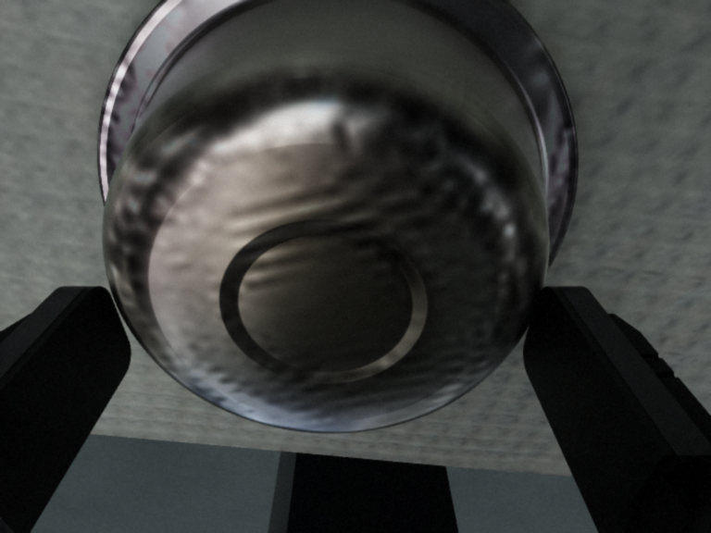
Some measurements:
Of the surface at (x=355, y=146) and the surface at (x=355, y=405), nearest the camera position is the surface at (x=355, y=146).
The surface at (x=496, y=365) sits 90 mm from the camera.
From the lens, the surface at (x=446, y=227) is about 69 mm away.
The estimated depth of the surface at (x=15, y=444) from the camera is 60 mm.
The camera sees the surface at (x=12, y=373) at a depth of 60 mm.
